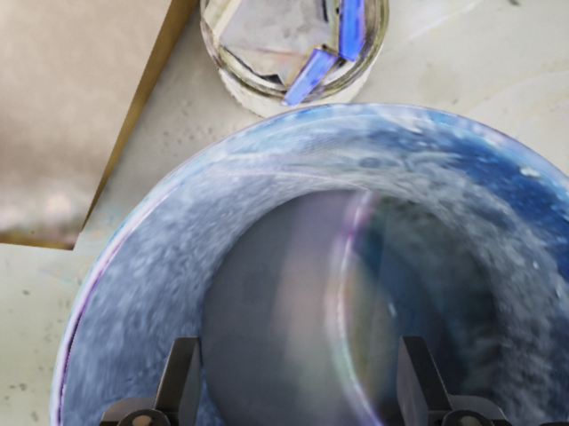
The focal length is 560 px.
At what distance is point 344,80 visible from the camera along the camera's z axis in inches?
18.14

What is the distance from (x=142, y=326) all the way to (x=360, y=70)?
275 millimetres

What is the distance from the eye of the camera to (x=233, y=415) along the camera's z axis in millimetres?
416

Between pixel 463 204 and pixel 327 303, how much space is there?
13.1 cm

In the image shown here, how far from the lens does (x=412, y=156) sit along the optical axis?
295 mm

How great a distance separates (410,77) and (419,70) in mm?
11

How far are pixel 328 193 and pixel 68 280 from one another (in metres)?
0.280

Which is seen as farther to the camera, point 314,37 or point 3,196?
point 314,37

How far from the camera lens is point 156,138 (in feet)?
1.791

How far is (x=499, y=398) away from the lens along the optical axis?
15.64 inches

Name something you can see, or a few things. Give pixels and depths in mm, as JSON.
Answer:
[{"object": "blue strip", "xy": [352, 11], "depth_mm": 449}]

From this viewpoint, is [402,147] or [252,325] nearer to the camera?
[402,147]

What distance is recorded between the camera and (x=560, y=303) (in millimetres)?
309

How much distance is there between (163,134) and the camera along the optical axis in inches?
21.50

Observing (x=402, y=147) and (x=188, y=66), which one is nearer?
(x=402, y=147)

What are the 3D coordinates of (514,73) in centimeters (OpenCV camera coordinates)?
(22.2, -13.5, 54.4)

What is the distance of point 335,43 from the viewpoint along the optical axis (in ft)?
1.494

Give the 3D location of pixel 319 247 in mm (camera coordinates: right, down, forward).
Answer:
(26, 26, 421)
